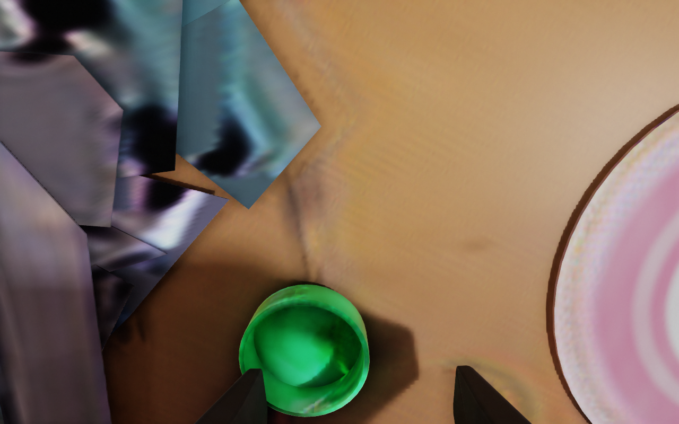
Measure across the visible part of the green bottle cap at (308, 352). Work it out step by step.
Physical size ~ 3.1 cm
Endpoints: (265, 299), (348, 402)
Size in the image = sqrt((348 - 265)**2 + (402 - 299)**2) = 132 px
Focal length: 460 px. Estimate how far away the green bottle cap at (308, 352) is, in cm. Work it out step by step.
Distance = focal length * physical size / size in the image = 460 * 3.1 / 132 = 10.8 cm
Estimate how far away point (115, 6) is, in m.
0.093
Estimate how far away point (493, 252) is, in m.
0.111
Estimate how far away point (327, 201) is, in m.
0.109
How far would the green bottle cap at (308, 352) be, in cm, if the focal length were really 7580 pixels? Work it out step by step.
Distance = focal length * physical size / size in the image = 7580 * 3.1 / 132 = 178.0 cm
